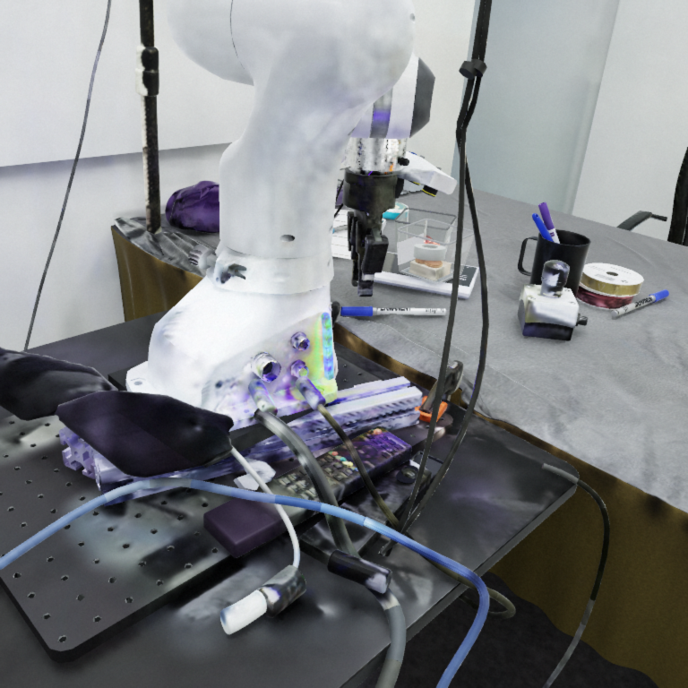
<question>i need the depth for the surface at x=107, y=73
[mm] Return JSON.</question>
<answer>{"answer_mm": 1184}</answer>
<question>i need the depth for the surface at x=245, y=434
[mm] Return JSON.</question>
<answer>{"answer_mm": 604}</answer>
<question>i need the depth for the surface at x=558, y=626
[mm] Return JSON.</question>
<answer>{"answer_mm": 811}</answer>
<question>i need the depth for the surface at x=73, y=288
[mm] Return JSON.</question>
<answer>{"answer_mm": 1313}</answer>
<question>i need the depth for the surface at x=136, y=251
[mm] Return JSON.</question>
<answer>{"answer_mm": 1233}</answer>
